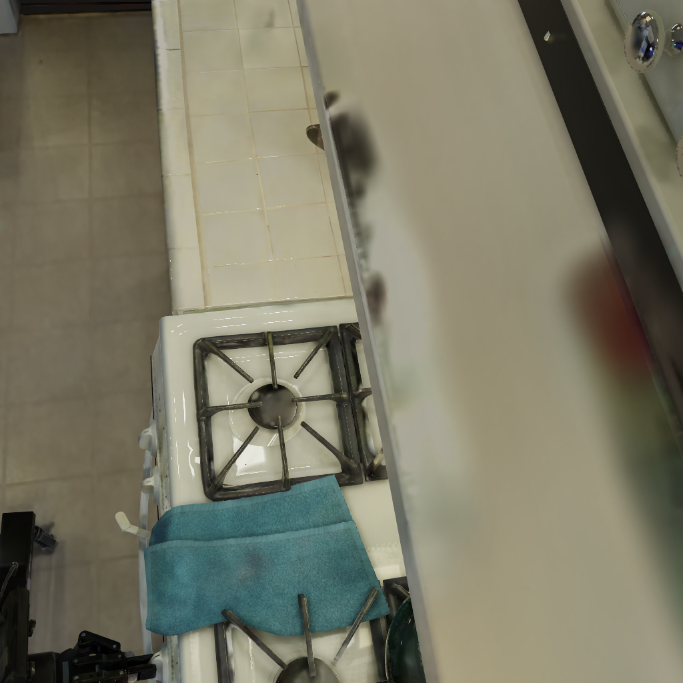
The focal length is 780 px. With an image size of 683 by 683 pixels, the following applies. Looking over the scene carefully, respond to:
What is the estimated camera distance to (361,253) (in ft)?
1.75

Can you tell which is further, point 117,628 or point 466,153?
point 117,628

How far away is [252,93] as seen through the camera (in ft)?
4.82

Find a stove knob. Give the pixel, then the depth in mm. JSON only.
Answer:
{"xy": [163, 675], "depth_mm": 1034}

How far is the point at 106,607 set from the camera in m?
1.88

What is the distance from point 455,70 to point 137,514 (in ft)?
5.47

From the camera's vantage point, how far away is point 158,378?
1.25m

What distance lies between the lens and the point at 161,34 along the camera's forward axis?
4.991 ft

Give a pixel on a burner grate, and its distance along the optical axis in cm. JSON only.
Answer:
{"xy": [331, 341], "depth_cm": 123.9}

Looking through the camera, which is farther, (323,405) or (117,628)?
(117,628)

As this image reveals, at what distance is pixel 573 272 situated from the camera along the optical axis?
0.49m

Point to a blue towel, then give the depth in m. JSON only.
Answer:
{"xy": [337, 573], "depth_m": 1.064}

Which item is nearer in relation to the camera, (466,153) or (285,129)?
(466,153)

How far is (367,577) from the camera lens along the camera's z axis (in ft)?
3.49

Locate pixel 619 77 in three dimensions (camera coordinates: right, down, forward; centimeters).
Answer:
(16.6, -15.7, 46.7)

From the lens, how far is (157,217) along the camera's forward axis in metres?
2.43

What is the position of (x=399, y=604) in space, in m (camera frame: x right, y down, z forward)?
(0.078, 0.355, 1.056)

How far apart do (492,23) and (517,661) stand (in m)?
0.44

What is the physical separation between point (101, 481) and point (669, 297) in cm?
183.2

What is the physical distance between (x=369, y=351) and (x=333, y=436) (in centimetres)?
68.0
